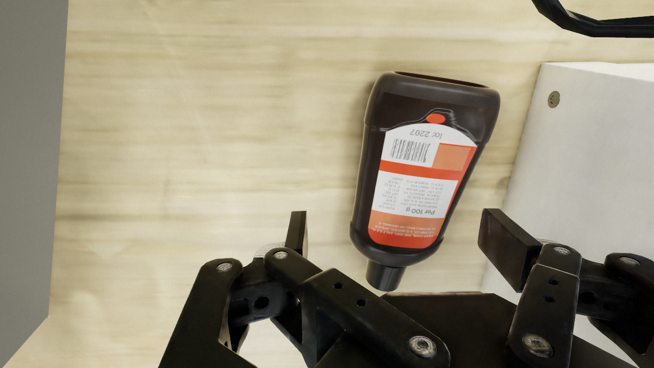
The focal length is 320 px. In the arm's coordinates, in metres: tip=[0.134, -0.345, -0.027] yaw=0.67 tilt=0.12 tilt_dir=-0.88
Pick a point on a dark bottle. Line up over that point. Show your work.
Dark bottle: pixel (445, 135)
Going straight down, the gripper lands at: (377, 182)
Offset right in the picture ~ 0.038 m
Offset up in the picture ~ 0.032 m
Picture right, in the arm's axes = (cos(yaw), sin(yaw)) = (cos(0.67), sin(0.67)) = (0.784, 0.621)
Picture up, in the arm's axes = (-sin(yaw), cos(yaw)) = (-0.621, 0.784)
Move = offset right * picture right + offset up * picture up = 0.038 * (0.784, 0.621) + 0.032 * (-0.621, 0.784) = (0.010, 0.049) m
New position = tip + move = (0.134, -0.345) + (0.010, 0.049) = (0.144, -0.296) m
Length of the move = sqrt(0.010**2 + 0.049**2) = 0.050 m
Lined up before the move (within 0.02 m)? 0.050 >= 0.02, so no
